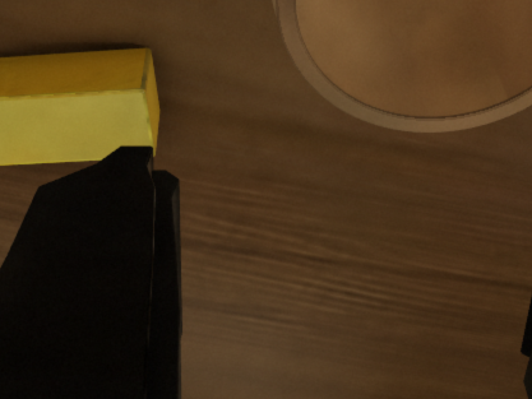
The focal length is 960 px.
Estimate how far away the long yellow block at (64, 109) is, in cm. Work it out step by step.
Real size ≈ 3.9 cm
Edges: (61, 53), (68, 161)
Size in the image = √((68 − 61)² + (161 − 53)²) = 108 px
Distance from the camera = focal length × real size ÷ size in the image = 960 × 3.9 ÷ 108 = 34.7 cm
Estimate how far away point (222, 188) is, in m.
0.38
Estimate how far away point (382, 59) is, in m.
0.16
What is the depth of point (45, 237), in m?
0.08
